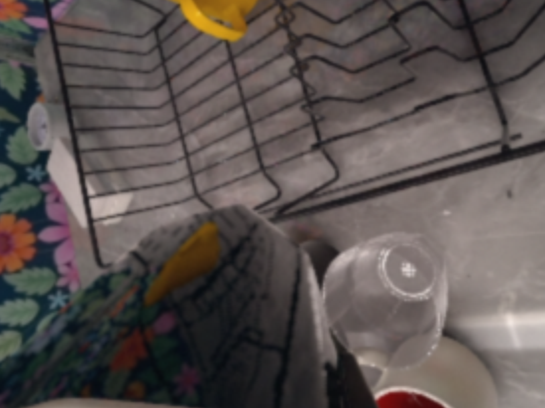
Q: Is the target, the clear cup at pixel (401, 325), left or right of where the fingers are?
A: Right
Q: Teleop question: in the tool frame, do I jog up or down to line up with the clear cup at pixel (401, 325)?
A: Down
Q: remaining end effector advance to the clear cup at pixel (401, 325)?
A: 12.9 centimetres
